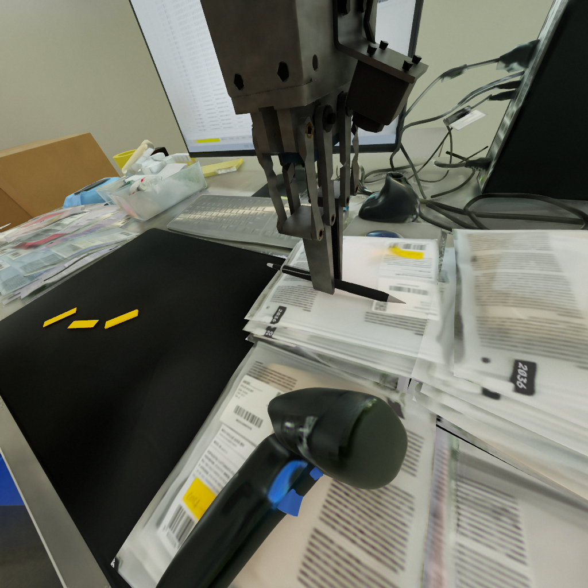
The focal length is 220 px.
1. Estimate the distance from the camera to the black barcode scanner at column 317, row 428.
Roughly 0.113 m.
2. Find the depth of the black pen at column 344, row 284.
Roughly 0.208 m.
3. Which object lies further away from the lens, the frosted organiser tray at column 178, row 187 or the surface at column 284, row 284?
The frosted organiser tray at column 178, row 187.
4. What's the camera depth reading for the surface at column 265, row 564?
Roughly 0.124 m.
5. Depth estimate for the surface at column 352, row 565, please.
Roughly 0.122 m.
